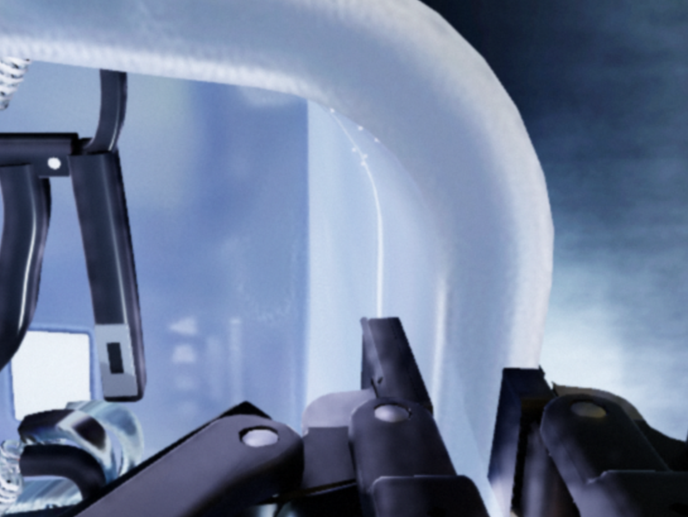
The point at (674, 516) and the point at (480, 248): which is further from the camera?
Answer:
The point at (480, 248).
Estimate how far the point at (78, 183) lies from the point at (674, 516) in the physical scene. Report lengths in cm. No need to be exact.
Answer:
26 centimeters.
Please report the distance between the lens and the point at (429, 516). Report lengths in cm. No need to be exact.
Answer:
10 centimeters.
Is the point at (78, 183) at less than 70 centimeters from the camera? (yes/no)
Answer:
Yes.
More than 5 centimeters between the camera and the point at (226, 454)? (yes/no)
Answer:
Yes.
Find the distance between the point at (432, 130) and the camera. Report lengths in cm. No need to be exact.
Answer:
13 centimeters.
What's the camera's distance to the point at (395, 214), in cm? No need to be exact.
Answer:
17 centimeters.
